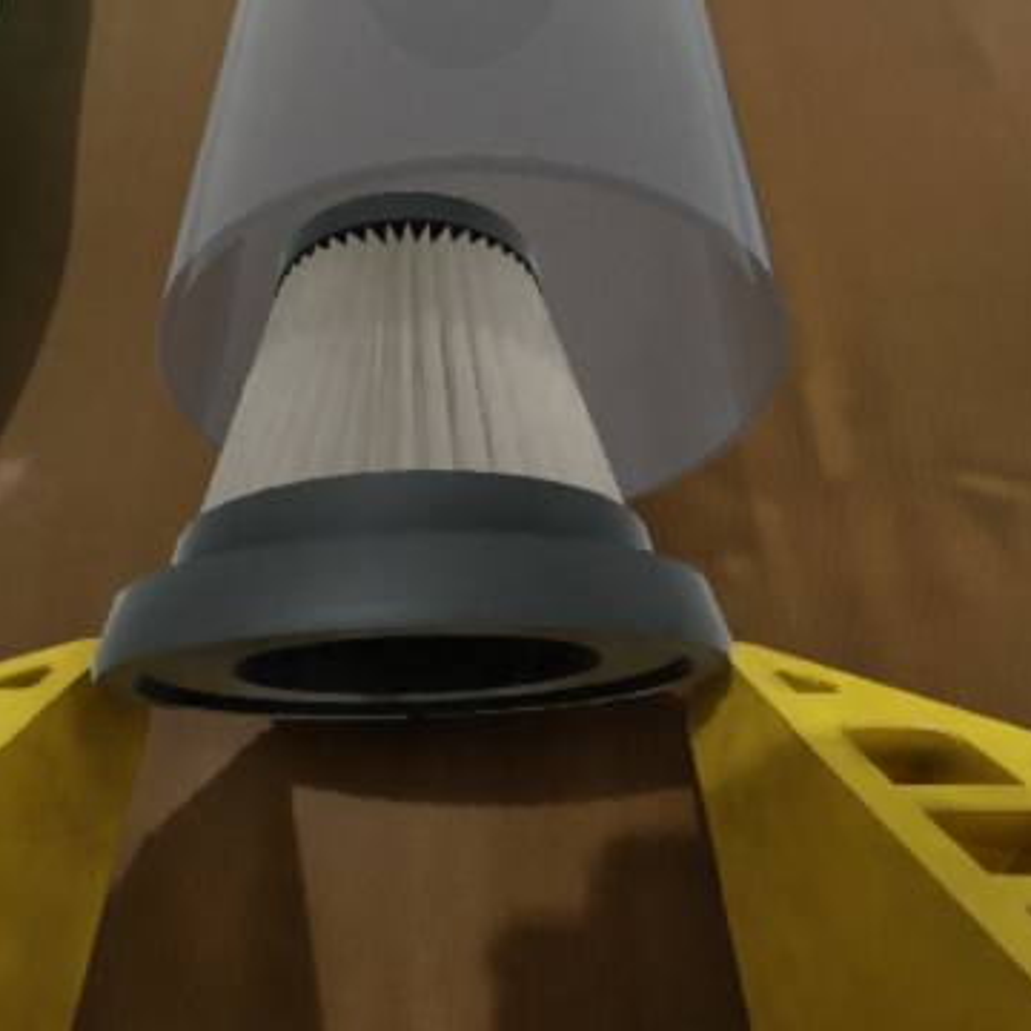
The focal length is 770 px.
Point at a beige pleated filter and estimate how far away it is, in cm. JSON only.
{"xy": [485, 568], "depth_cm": 6.1}
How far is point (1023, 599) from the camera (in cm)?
13.5
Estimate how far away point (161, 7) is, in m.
0.200
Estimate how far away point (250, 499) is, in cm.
7.4
